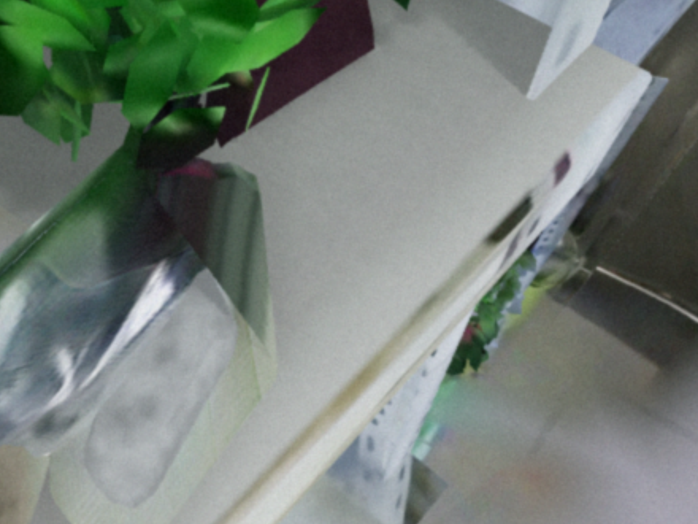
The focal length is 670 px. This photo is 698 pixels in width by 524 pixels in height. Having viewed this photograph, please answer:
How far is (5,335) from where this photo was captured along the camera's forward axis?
83mm

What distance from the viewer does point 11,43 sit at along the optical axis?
3.35 inches

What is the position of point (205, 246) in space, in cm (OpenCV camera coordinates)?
(-2.6, -0.3, 11.8)

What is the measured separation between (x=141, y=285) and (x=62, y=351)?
21 millimetres

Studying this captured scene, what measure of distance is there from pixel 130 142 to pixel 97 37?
1.6 centimetres

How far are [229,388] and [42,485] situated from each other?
0.131ft

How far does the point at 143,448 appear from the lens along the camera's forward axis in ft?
0.38

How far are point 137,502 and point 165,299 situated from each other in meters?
0.04

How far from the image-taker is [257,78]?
179 millimetres

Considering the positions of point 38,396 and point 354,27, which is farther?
point 354,27

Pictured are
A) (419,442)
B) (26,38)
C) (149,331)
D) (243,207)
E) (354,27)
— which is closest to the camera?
(26,38)

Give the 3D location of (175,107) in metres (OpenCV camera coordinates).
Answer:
(-0.030, -0.026, 0.113)

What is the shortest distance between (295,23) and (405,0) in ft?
0.17

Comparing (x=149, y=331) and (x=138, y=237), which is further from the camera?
(x=149, y=331)

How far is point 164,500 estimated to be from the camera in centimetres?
11.9

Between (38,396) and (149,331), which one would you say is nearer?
(38,396)

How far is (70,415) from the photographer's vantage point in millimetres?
115

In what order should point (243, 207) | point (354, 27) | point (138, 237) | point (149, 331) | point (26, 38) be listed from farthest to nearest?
1. point (354, 27)
2. point (243, 207)
3. point (149, 331)
4. point (138, 237)
5. point (26, 38)

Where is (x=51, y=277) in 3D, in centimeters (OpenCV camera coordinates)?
(-4.1, 0.2, 8.8)

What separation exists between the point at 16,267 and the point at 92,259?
0.47 inches

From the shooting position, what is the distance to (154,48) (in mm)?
83

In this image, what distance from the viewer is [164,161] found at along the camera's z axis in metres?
0.10

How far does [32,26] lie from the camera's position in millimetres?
84
